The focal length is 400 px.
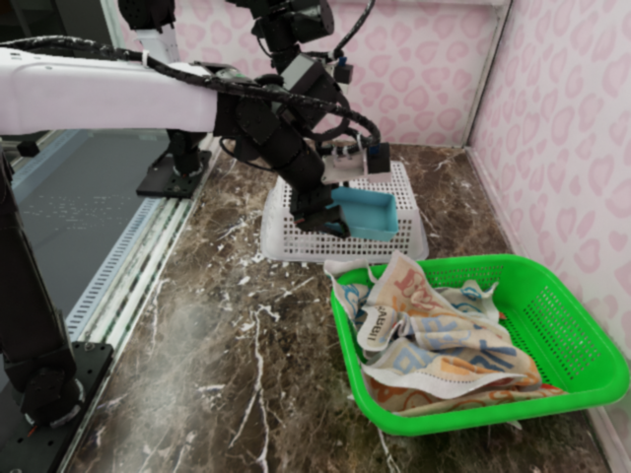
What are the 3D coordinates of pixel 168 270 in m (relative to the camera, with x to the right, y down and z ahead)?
(-0.287, 0.066, 0.773)

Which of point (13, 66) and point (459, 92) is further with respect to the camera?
point (459, 92)

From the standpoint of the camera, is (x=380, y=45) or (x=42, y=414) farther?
(x=380, y=45)

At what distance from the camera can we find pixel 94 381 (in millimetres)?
573

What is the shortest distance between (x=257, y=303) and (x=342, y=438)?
273mm

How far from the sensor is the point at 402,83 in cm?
114.7

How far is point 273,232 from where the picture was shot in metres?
0.785

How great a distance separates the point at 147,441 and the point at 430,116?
109.1 cm

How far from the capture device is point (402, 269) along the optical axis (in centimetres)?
64.8

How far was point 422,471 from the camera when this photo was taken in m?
0.515

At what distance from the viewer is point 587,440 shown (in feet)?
1.803

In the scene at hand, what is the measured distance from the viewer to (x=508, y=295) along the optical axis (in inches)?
27.97

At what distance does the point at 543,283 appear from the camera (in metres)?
0.659

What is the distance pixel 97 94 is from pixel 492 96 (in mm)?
1047

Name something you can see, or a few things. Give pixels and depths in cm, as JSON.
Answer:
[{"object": "green plastic basket", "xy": [511, 287], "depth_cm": 70.2}]

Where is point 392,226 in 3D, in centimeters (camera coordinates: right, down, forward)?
(11.8, -1.6, 60.7)

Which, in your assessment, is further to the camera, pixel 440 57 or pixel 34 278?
pixel 440 57

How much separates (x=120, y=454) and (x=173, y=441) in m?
0.066
